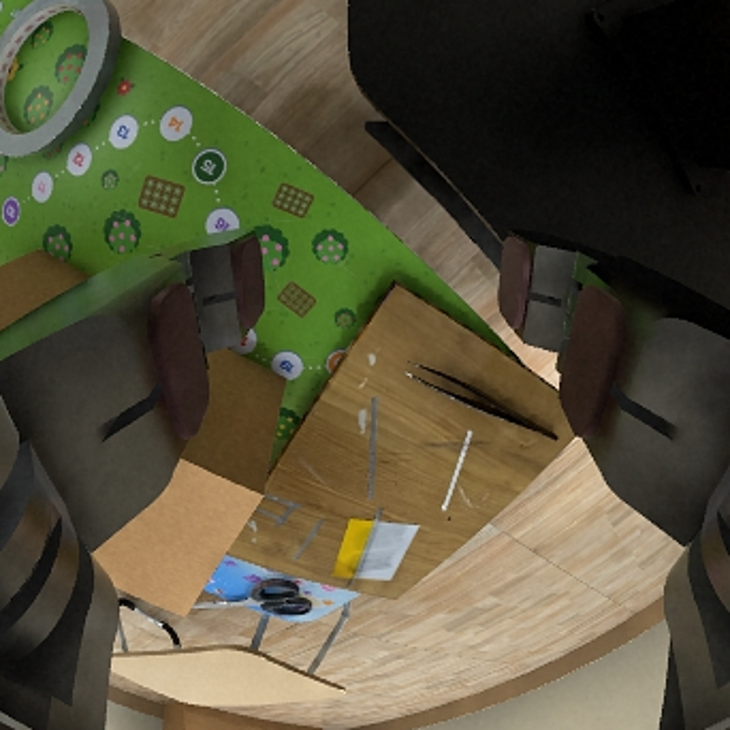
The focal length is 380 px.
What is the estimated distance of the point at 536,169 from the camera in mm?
225

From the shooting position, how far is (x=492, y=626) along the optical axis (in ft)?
3.53

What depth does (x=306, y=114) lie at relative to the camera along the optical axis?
0.41 meters

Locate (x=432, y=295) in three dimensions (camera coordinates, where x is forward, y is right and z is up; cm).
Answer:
(22.5, 4.0, 4.2)

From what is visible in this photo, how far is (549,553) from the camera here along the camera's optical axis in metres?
0.87

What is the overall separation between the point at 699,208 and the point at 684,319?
0.34 metres

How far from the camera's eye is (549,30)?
174 millimetres

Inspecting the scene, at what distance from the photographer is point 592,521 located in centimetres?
82.1

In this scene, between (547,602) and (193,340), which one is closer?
(193,340)

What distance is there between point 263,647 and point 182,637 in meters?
0.30

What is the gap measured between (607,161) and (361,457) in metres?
0.29

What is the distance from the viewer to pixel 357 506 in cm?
28.9

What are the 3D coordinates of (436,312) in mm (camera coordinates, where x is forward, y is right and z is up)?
(218, 41, 31)

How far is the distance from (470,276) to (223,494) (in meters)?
0.46

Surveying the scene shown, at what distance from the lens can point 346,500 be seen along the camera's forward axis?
0.934 ft

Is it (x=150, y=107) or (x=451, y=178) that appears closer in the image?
(x=150, y=107)

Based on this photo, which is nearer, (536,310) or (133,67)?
(536,310)
